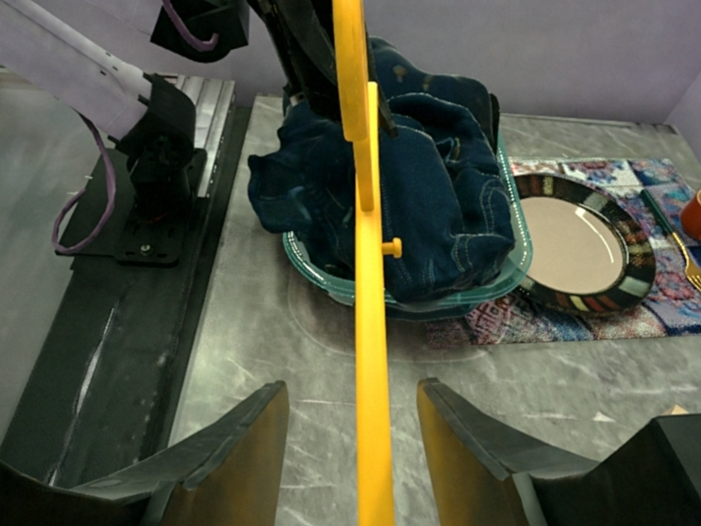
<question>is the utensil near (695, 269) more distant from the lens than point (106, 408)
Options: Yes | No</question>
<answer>Yes</answer>
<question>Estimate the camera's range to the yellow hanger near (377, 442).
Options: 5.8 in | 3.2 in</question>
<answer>5.8 in</answer>
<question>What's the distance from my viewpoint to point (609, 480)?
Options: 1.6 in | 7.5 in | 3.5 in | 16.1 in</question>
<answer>1.6 in</answer>
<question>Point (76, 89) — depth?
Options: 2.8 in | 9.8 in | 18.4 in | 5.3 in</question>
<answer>18.4 in</answer>
